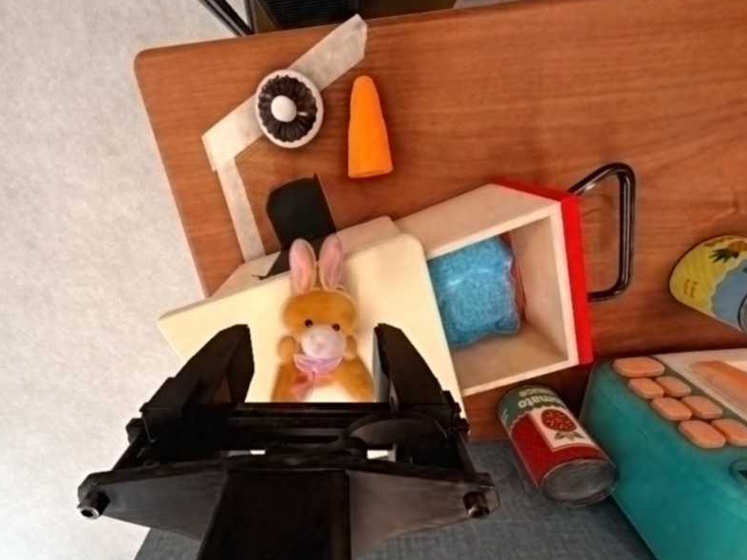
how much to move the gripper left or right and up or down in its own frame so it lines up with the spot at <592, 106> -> Right: 18.8cm, up: 10.9cm
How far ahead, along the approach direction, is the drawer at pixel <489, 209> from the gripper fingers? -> 7.7cm
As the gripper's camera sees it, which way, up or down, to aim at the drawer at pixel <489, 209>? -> Up
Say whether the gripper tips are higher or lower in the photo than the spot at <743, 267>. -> Lower
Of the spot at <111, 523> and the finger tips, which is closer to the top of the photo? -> The finger tips
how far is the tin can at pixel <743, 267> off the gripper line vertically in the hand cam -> Up: 0.3cm
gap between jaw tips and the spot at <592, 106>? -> 25.3cm
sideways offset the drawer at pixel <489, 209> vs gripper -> Right: 10.3cm
